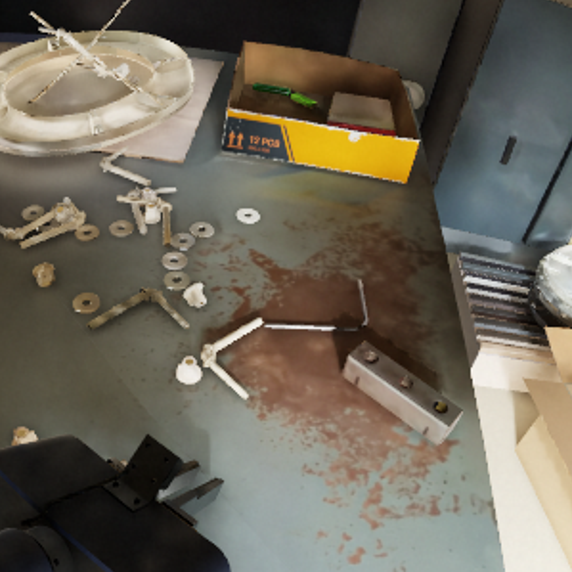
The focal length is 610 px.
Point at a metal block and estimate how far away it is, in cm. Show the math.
Pixel: (383, 383)
Edges: (348, 355), (453, 429)
Size in pixels = √((453 − 348)² + (429 − 355)²) = 128 px
Physical size ≈ 12.1 cm
Depth = focal length × physical size / size in pixels = 610 × 12.1 / 128 = 57.7 cm
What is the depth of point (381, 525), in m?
0.504
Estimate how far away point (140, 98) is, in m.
0.855
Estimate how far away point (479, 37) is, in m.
1.586
